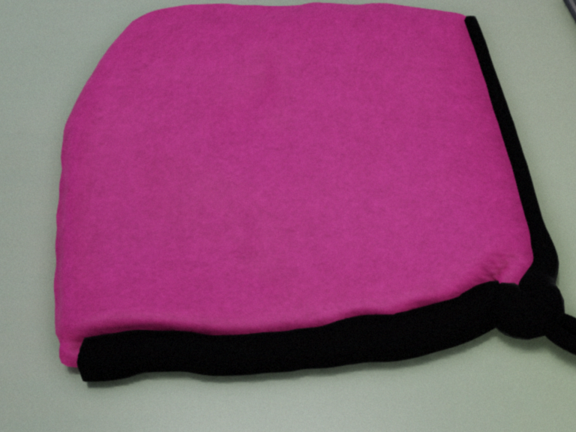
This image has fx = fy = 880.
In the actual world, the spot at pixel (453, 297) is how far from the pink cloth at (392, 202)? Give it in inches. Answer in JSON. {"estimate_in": 1.7}
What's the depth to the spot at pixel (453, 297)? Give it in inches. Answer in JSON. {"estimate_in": 11.0}
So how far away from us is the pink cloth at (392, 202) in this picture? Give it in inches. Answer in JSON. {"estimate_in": 11.9}
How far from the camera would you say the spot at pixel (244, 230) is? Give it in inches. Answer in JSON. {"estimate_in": 11.9}
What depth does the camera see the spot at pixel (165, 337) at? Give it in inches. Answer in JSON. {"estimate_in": 11.0}
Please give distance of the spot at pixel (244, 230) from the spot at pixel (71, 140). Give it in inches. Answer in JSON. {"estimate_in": 3.2}
